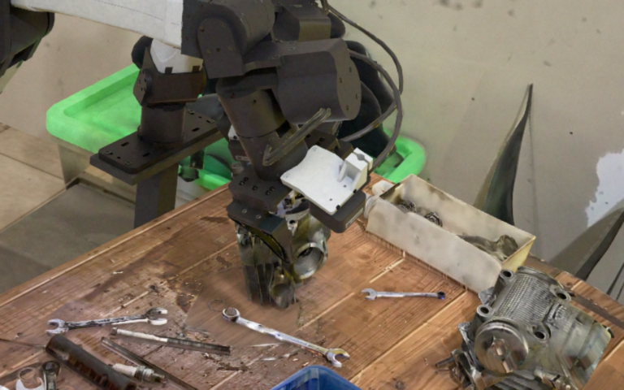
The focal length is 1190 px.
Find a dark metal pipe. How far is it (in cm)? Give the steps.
Location: (102, 380)
Edges: (83, 378), (97, 357)
Span in the image = √((97 - 83)² + (378 - 357)²) = 25 px
Real span ≈ 2.6 cm
Distance from the camera = focal length · real span / span in the image = 1190 · 2.6 / 25 = 123.8 cm
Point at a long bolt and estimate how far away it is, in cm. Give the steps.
Location: (169, 340)
Edges: (110, 330), (228, 350)
Span in the image = √((228 - 110)² + (350 - 330)²) = 120 px
Real span ≈ 13.6 cm
Distance from the camera = focal length · real span / span in the image = 1190 · 13.6 / 120 = 134.9 cm
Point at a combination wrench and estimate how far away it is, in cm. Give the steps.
Location: (244, 322)
Edges: (221, 313), (336, 357)
Span in the image = √((336 - 221)² + (357 - 313)²) = 123 px
Real span ≈ 14.7 cm
Distance from the camera = focal length · real span / span in the image = 1190 · 14.7 / 123 = 142.2 cm
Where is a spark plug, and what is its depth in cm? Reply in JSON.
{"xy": [145, 373], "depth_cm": 129.4}
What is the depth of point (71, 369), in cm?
129.3
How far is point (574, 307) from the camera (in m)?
1.336
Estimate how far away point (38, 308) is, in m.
1.389
